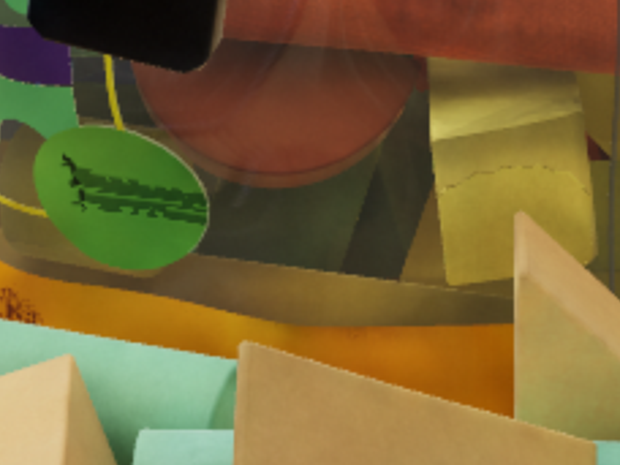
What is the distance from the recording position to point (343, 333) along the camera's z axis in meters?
0.75

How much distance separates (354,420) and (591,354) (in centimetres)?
8.8

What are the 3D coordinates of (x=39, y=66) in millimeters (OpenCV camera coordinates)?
(-66, -40, 755)

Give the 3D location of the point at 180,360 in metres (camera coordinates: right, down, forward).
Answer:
(-0.031, 0.030, 0.738)

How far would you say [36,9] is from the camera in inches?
14.10

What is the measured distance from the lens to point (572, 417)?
71.4 centimetres

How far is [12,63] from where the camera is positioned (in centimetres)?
76.1

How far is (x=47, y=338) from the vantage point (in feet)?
2.46

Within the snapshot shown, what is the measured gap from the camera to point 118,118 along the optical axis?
74.6cm

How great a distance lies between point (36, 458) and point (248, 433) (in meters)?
0.08

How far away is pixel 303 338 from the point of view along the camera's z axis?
29.64 inches

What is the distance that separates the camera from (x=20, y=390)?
71.4 cm

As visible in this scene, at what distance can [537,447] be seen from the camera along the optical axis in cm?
67.5

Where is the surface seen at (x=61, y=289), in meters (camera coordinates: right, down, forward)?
(-0.063, 0.014, 0.780)
